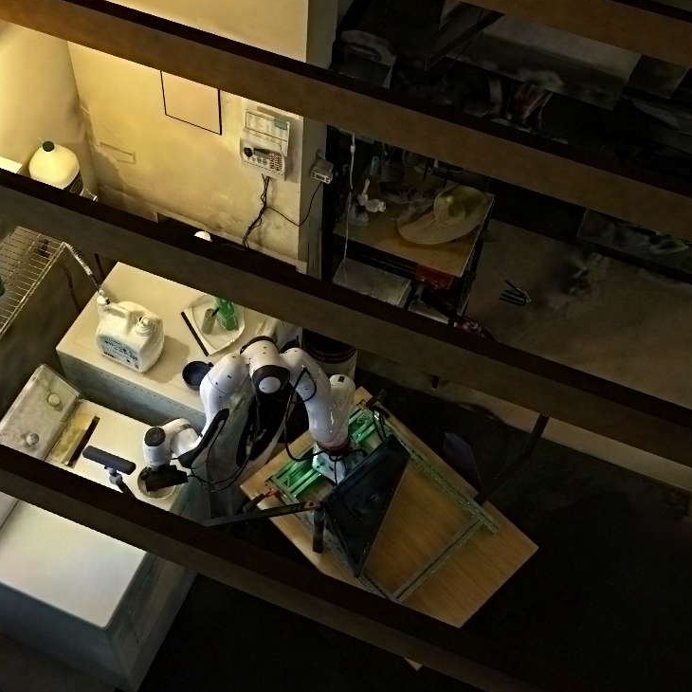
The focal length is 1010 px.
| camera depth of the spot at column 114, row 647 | 3.53 meters. |
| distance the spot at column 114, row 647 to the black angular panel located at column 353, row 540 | 0.93 meters. |
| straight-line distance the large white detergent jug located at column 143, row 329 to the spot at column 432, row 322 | 1.72 meters. |
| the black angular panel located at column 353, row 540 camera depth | 3.44 meters. |
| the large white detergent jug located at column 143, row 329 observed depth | 3.59 meters. |
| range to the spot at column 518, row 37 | 3.51 meters. |
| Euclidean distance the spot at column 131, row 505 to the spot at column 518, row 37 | 2.35 meters. |
